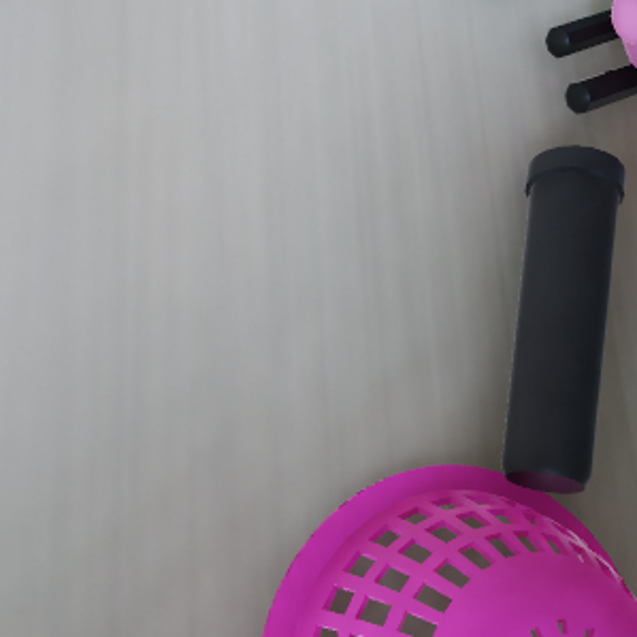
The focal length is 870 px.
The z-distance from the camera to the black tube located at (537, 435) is 15.4 centimetres.
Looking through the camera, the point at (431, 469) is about 15.9 centimetres away.
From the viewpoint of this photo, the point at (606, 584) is 13.6 centimetres away.
